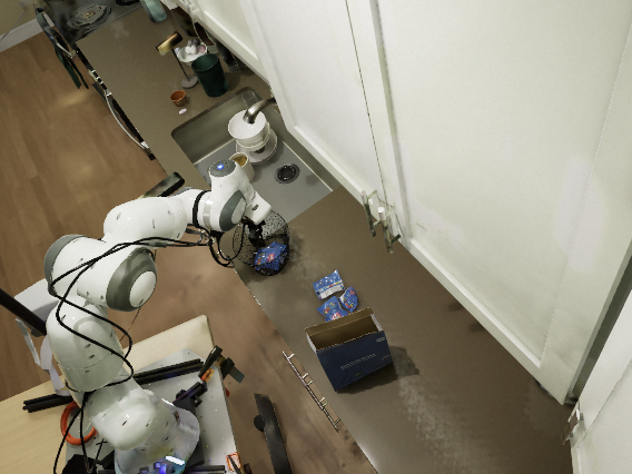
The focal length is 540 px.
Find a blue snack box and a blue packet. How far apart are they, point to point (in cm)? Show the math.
Blue snack box: at (363, 353), depth ≈ 134.7 cm
Blue packet: at (329, 283), depth ≈ 163.5 cm
Offset in the image plane ≈ 14.4 cm
Depth offset = 163.5 − 134.7 = 28.8 cm
Total distance = √(offset in the image plane² + depth offset²) = √(14.4² + 28.8²) = 32.2 cm
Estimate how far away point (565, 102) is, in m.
0.510
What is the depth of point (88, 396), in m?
1.117
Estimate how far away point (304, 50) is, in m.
1.028
